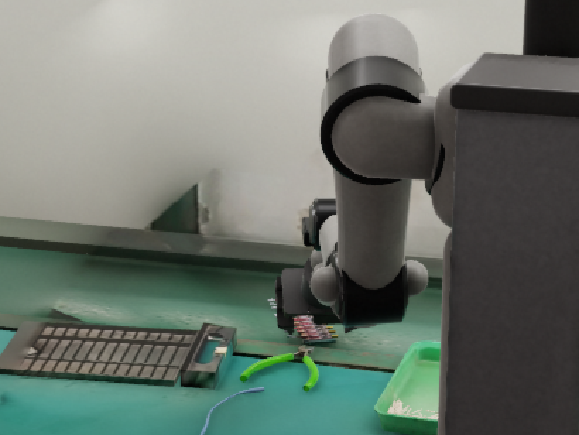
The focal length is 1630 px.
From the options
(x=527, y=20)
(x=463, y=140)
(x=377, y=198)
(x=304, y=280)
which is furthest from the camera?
(x=304, y=280)

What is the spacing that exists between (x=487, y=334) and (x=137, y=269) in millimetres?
1232

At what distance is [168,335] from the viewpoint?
206.0 cm

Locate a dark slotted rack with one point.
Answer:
[76,356]

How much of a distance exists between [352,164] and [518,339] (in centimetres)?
23.7

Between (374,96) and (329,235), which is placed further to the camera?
(329,235)

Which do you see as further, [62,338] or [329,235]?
[62,338]

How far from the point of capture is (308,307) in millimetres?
2027

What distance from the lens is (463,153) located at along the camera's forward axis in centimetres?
117.6

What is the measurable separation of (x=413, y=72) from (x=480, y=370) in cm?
29.7

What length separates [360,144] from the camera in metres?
1.342

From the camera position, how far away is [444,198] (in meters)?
1.344

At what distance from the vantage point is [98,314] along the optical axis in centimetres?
220.6

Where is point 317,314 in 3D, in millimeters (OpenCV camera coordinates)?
(34, 120, 2026)

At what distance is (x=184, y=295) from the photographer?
2.277m

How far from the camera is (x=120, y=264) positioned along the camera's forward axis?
2404mm

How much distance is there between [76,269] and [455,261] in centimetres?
126.0

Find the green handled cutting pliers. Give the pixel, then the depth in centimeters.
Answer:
(288, 356), 200.1 centimeters

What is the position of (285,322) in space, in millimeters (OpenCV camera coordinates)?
(-4, 132, 2046)
